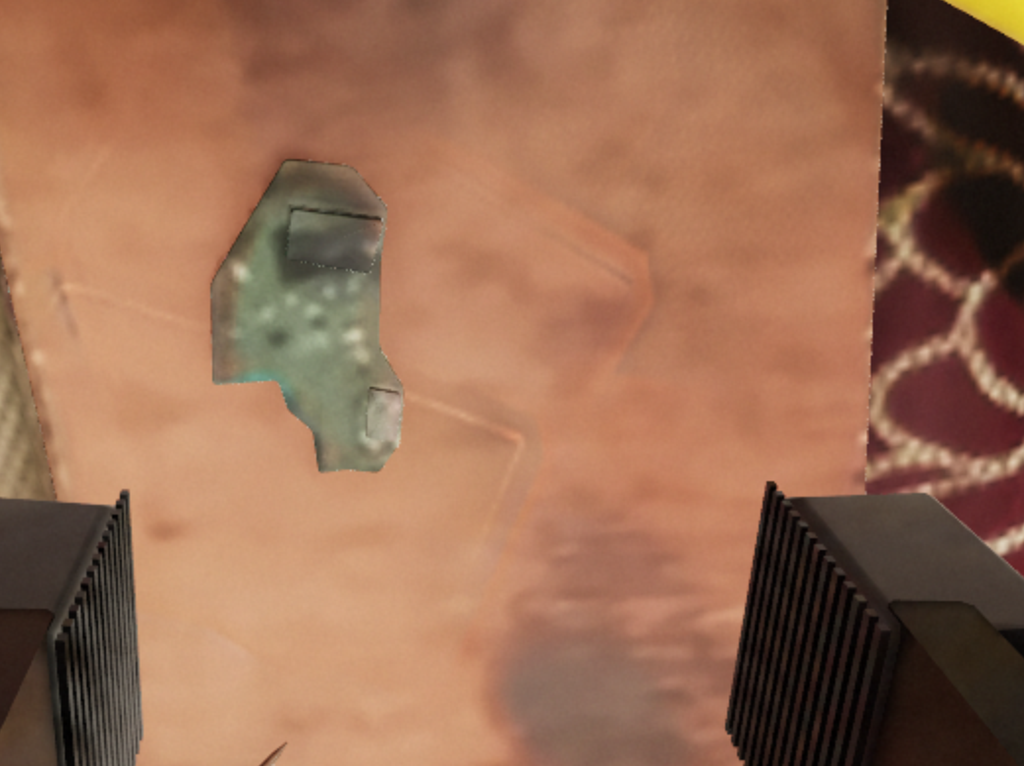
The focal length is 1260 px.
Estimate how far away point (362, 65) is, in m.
0.153
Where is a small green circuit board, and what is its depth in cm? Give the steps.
Position in the image: (278, 321)
Edge pixels: (299, 159), (310, 427)
Apparent size = sqrt((310 - 299)^2 + (427 - 159)^2) = 268 px
Actual size ≈ 3.5 cm
Depth = focal length * actual size / apparent size = 1260 * 3.5 / 268 = 16.5 cm
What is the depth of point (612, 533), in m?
0.177
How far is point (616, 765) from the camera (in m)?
0.191
